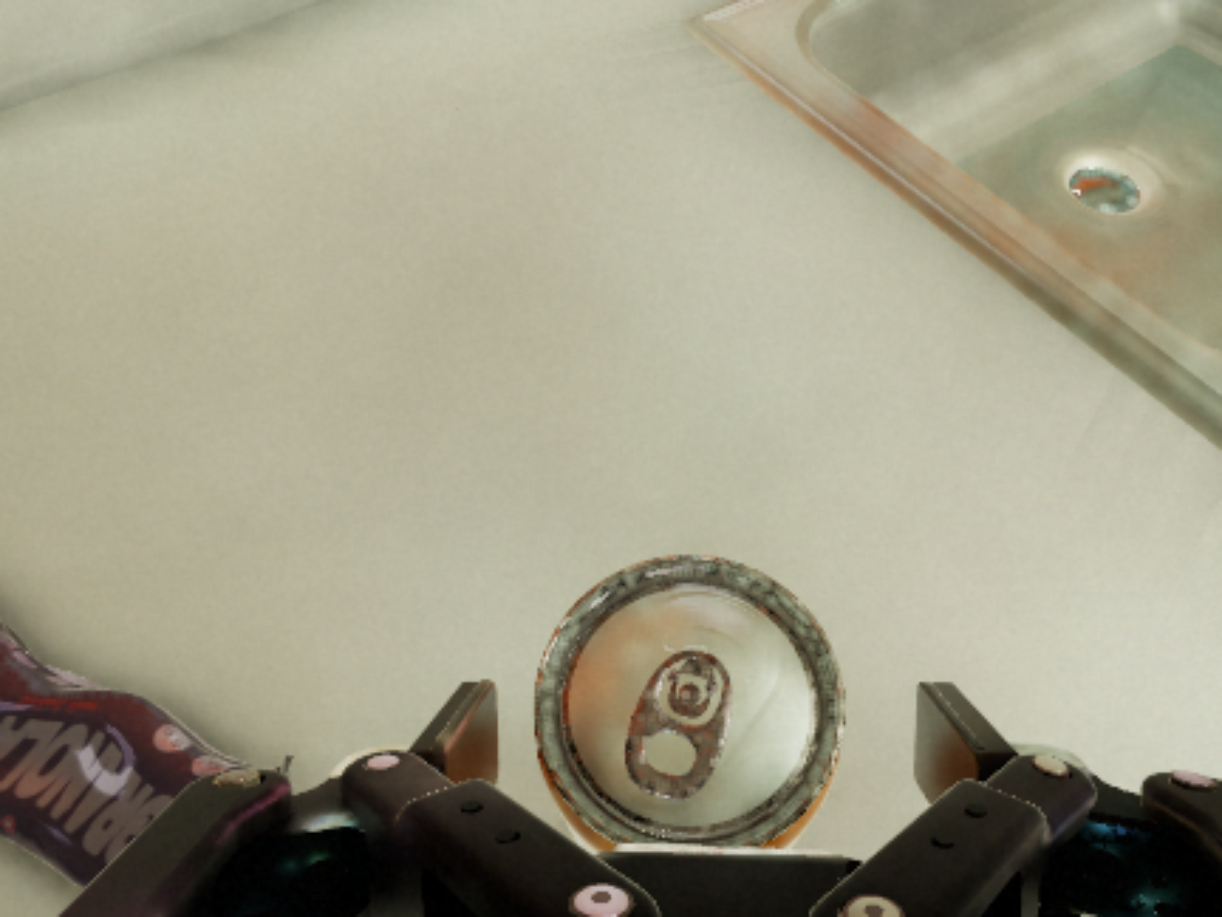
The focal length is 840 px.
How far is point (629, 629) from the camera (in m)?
0.152
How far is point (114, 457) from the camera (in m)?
0.291
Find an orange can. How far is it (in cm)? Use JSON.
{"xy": [731, 740], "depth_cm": 14.2}
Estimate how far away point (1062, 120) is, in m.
0.577
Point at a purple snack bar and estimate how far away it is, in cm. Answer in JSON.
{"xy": [49, 759], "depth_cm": 22.2}
